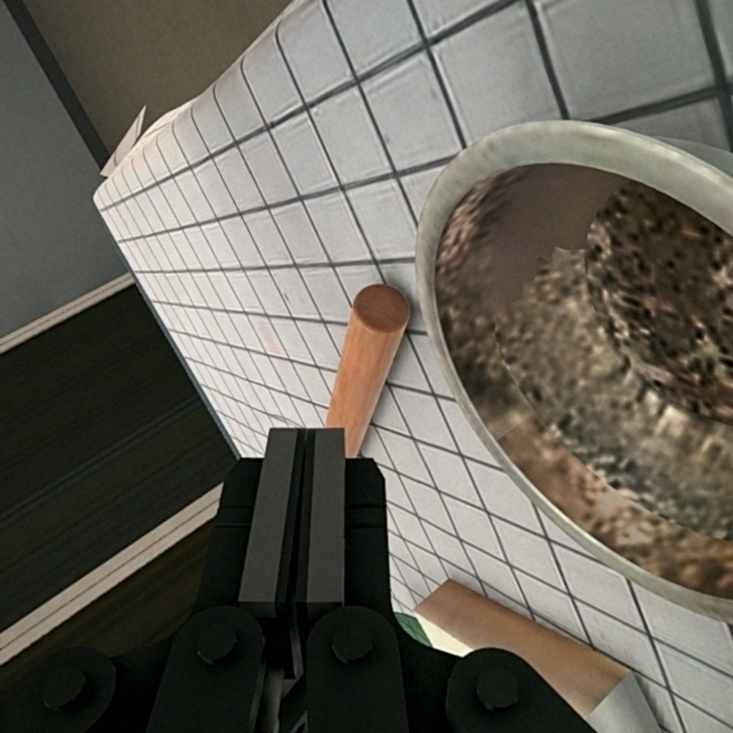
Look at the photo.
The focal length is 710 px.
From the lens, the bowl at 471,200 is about 17.9 cm away.
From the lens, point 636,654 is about 33.9 cm away.
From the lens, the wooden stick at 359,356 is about 34.6 cm away.
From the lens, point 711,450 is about 20.3 cm away.
